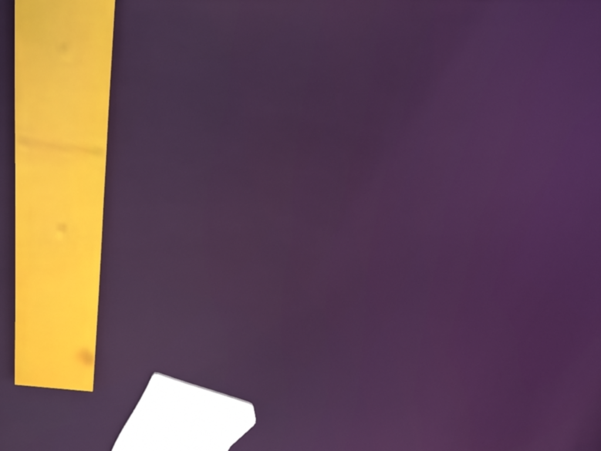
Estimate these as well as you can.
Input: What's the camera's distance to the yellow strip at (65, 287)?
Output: About 17.7 centimeters.
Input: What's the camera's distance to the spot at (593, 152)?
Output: About 18.0 centimeters.
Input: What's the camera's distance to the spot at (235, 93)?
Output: About 16.1 centimeters.
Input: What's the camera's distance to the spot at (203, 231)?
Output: About 17.7 centimeters.
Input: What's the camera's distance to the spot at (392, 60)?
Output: About 16.2 centimeters.
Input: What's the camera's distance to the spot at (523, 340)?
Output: About 20.6 centimeters.
